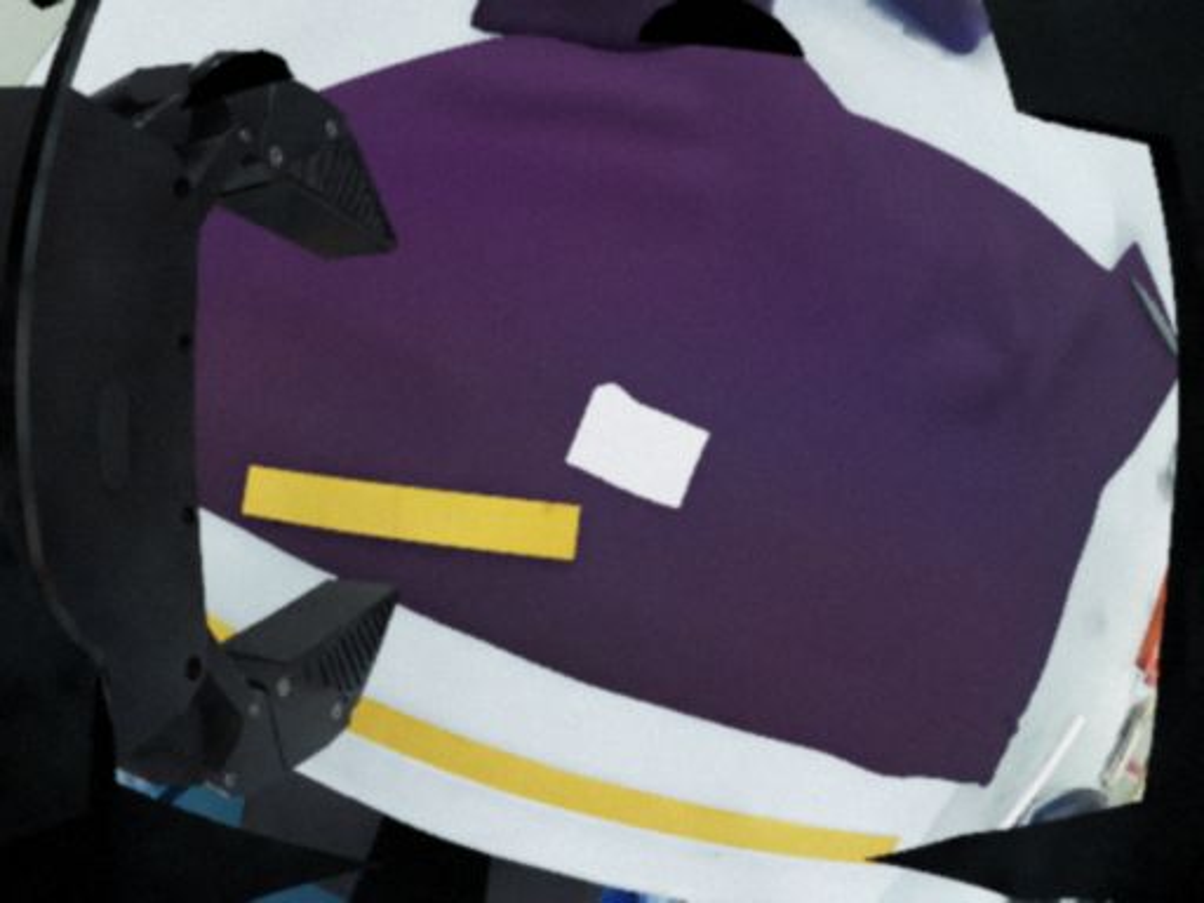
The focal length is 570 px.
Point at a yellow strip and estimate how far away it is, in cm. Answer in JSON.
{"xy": [455, 527], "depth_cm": 25.5}
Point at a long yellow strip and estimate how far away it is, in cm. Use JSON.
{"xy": [487, 770], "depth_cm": 25.8}
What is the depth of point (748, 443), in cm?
27.1
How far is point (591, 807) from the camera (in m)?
0.263
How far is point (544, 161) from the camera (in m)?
0.259
